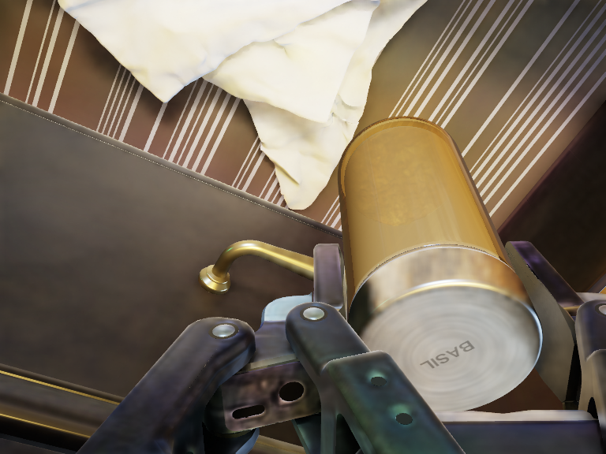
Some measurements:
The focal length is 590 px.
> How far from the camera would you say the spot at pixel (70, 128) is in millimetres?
338
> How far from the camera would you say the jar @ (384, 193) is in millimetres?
162
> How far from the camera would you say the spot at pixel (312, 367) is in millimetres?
107
